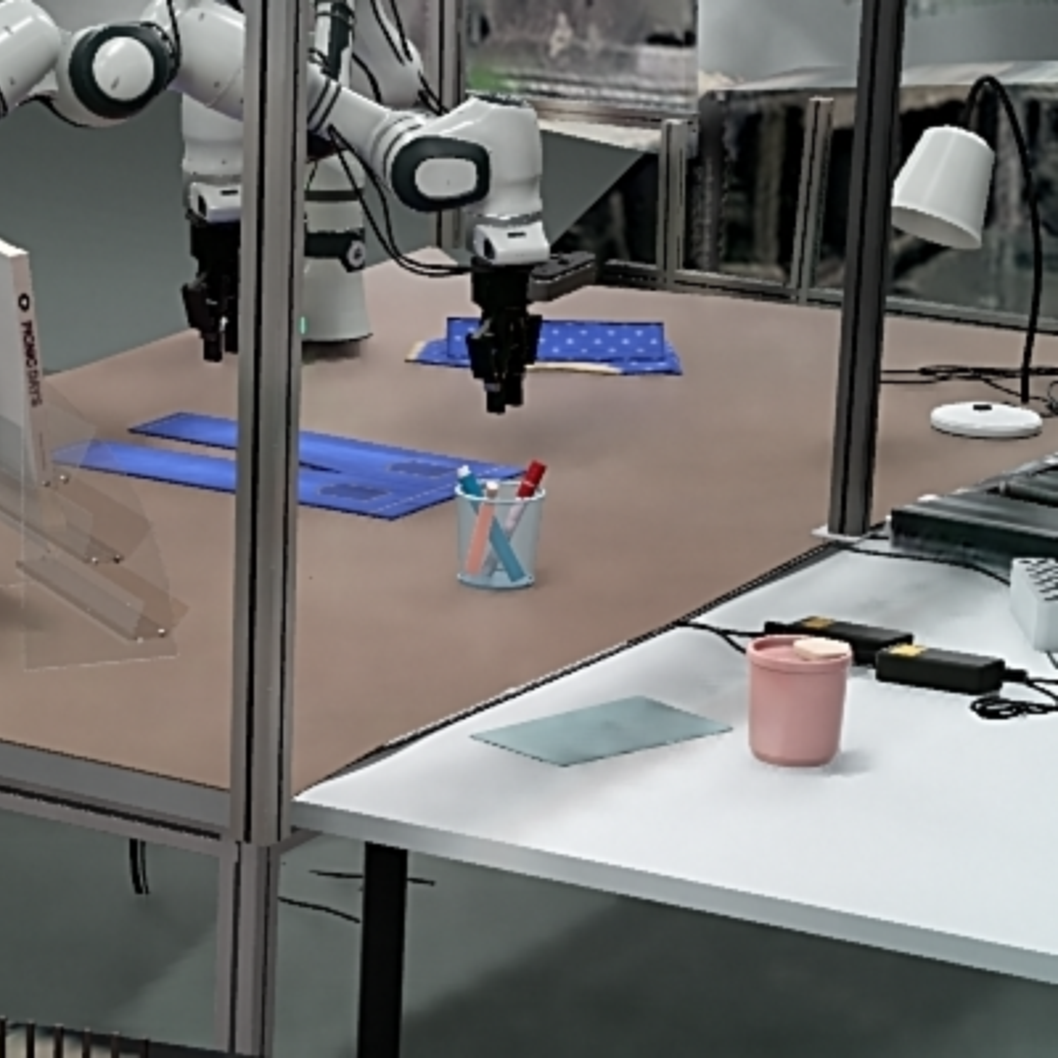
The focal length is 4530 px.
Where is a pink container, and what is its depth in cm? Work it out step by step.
Position in the image: (808, 723)
Endpoints: (798, 634), (798, 766)
Apparent size = 766 - 634 = 132 px
Actual size ≈ 12.3 cm
Depth = focal length × actual size / apparent size = 4530 × 12.3 / 132 = 422.1 cm
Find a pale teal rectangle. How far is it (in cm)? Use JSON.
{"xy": [567, 741], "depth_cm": 415.5}
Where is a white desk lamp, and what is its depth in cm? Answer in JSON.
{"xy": [961, 157], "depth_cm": 540.9}
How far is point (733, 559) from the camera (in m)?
4.860
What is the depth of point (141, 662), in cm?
438.4
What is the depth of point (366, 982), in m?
4.088
